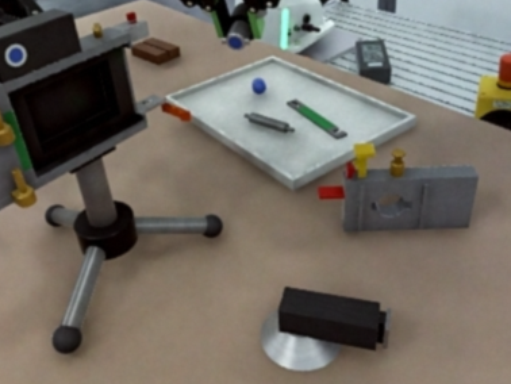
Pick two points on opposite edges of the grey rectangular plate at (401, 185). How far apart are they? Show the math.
Real size ~ 12.5 cm
Edges: (317, 188), (476, 184)
Size in pixels = sqrt((476 - 317)**2 + (188 - 184)**2) = 159 px
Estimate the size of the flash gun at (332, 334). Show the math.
Real size ~ 8.8 cm
Edges: (262, 323), (387, 344)
Size in pixels = sqrt((387 - 262)**2 + (344 - 323)**2) = 127 px
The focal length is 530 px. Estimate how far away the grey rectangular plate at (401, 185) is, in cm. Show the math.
Depth = focal length * real size / size in pixels = 530 * 12.5 / 159 = 41.7 cm
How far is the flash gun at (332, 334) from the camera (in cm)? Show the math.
Depth = focal length * real size / size in pixels = 530 * 8.8 / 127 = 36.7 cm
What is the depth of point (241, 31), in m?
0.55
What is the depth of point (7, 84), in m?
0.31
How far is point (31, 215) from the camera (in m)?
0.52
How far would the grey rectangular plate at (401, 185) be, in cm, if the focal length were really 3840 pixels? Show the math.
Depth = focal length * real size / size in pixels = 3840 * 12.5 / 159 = 301.9 cm
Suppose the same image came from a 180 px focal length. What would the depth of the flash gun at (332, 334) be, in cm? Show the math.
Depth = focal length * real size / size in pixels = 180 * 8.8 / 127 = 12.5 cm
